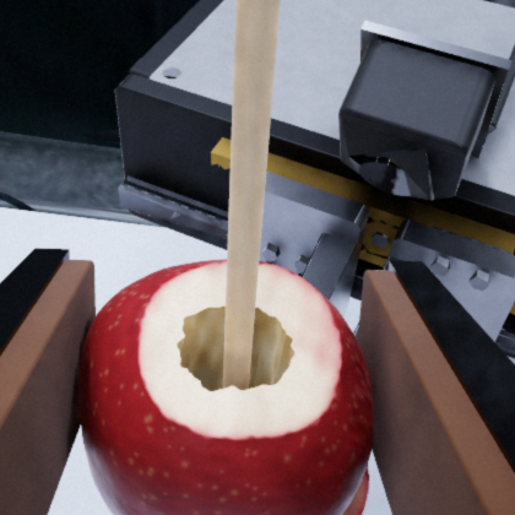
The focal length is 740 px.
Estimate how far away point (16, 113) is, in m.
1.31
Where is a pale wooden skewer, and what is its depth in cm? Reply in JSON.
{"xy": [251, 60], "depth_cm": 4.6}
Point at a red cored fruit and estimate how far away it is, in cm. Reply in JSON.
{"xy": [275, 462], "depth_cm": 6.3}
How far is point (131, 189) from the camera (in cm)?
19.2
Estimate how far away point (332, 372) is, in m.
0.07
